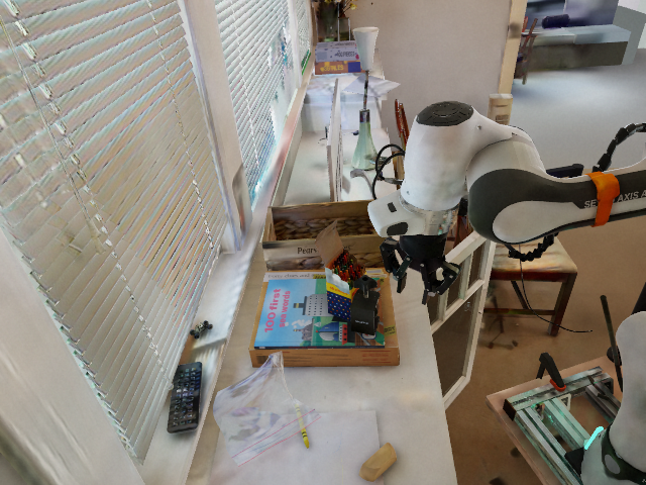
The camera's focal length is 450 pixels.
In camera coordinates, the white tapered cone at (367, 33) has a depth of 1.752 metres.
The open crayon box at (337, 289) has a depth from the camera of 0.887 metres.
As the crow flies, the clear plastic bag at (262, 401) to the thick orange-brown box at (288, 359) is 0.129 metres.
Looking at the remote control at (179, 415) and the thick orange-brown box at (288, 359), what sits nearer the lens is the remote control.
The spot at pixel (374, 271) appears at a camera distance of 1.061 metres.
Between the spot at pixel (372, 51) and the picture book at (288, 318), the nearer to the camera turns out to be the picture book at (288, 318).
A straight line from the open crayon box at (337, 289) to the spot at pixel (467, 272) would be 0.740 metres long.
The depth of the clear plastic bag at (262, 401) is 0.780 metres.
